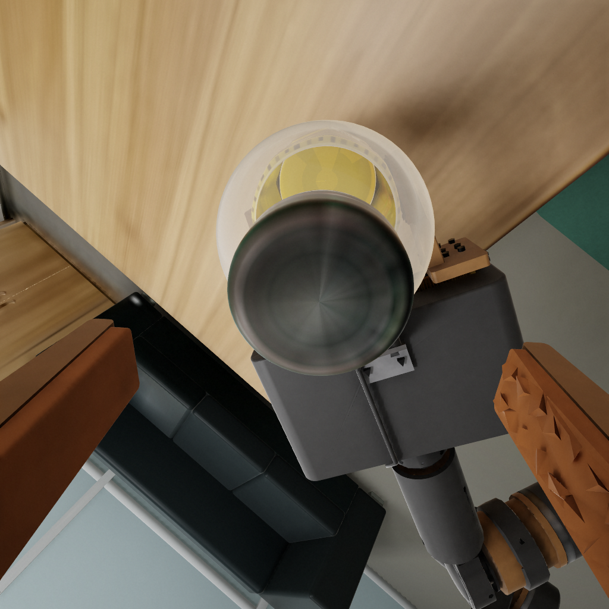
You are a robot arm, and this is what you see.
- Of the spot at (605,254) and the spot at (422,370), which is a longer way from the camera?
- the spot at (605,254)
- I'm trying to tell which is farther from the camera, the spot at (586,518) or the spot at (449,341).
- the spot at (449,341)
- Does the gap between the lens and the spot at (500,341) exceed 97 millimetres? Reply YES or NO.
- YES
- please estimate depth for the spot at (451,435)
- 217 millimetres
- What's the distance to the spot at (476,424) from the camera position?
- 213 millimetres
- Measure how far the spot at (422,370) and the spot at (605,254) are from each other.
- 726 millimetres
- What is the distance between the spot at (500,341) and the spot at (476,424), measured point to point?
- 51 millimetres
